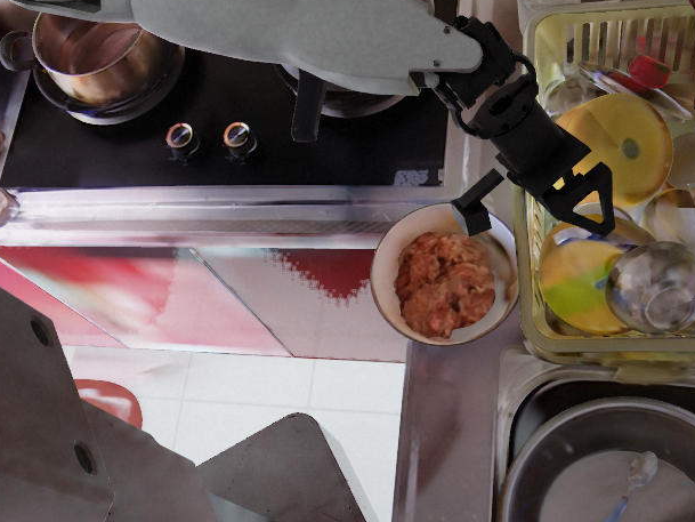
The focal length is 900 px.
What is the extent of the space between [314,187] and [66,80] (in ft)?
1.269

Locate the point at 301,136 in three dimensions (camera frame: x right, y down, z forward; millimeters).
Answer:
(-56, -152, 1098)

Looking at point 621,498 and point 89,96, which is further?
point 89,96

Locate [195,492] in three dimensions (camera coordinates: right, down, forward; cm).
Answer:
(-19.2, 29.2, 114.0)

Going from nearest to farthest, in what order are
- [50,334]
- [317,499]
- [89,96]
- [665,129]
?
1. [50,334]
2. [665,129]
3. [89,96]
4. [317,499]

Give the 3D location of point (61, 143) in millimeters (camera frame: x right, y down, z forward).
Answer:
(-458, -188, 1444)

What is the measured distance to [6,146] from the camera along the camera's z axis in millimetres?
1474

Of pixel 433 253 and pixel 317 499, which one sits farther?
pixel 317 499

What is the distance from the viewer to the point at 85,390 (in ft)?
6.895

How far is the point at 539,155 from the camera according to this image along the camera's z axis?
844 mm

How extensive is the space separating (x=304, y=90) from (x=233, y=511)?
0.626m

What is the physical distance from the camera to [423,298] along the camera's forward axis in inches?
46.00

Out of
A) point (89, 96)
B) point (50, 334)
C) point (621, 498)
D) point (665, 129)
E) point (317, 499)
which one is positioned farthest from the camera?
point (317, 499)

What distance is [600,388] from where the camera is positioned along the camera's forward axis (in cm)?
117.2

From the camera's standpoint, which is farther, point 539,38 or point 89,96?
point 89,96

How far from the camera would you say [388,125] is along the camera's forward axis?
1.320 metres

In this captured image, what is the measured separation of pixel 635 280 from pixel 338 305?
0.702 meters

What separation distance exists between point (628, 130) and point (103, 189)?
0.792m

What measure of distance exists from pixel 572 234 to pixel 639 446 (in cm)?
33.9

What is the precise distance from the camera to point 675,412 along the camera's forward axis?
3.585ft

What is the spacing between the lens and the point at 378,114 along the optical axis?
1.331 meters

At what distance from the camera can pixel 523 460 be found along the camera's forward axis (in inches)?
43.75

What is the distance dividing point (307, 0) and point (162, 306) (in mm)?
1007
